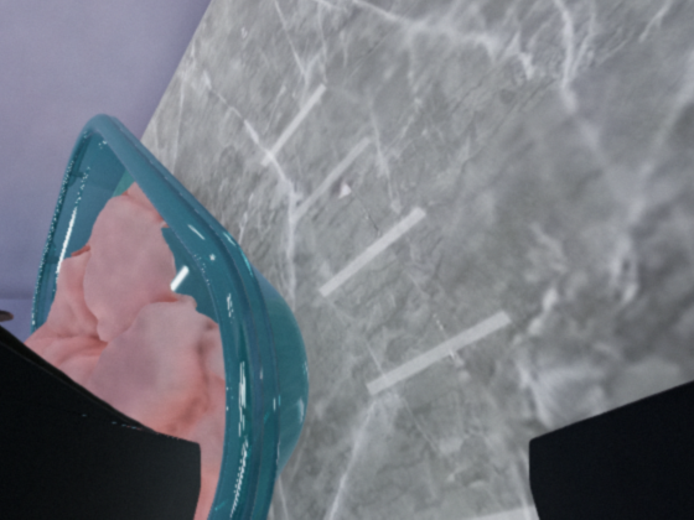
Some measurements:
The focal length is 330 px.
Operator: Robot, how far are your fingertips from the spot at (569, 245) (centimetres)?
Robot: 10.2
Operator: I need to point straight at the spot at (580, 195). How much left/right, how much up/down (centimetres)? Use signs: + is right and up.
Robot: +8.3, +5.7
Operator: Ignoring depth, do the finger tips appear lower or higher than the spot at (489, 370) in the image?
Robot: lower
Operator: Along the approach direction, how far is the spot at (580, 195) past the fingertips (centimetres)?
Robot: 5.0
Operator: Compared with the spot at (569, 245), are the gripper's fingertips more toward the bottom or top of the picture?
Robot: bottom
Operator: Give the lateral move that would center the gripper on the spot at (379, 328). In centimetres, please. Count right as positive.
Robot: +2.1
